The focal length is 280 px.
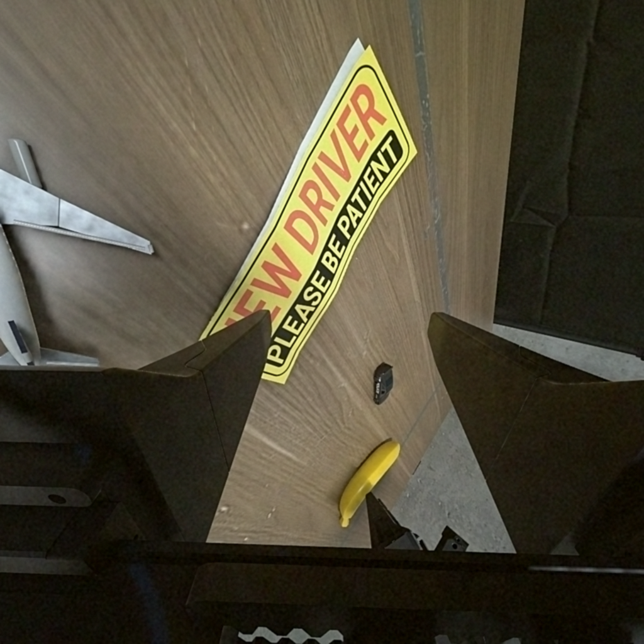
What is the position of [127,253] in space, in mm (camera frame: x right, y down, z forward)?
(-107, -38, 152)

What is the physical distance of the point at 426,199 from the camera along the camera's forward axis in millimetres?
350

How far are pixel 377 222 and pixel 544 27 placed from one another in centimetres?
38.3

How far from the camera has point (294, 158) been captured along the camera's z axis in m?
0.204

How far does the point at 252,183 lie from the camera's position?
189 mm

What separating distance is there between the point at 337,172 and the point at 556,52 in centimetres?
42.5

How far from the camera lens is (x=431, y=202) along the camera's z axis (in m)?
0.360

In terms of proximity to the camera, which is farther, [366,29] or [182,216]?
[366,29]

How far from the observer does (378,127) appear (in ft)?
0.799

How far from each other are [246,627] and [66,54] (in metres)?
0.196

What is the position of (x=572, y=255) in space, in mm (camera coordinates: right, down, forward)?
(542, -143, 598)

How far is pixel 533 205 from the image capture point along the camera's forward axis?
55.9 cm

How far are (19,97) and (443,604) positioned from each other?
19.7 centimetres

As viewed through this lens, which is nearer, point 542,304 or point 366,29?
point 366,29

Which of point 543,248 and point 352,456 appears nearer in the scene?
point 352,456

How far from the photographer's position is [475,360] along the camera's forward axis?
8.0 cm

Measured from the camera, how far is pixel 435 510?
0.705m
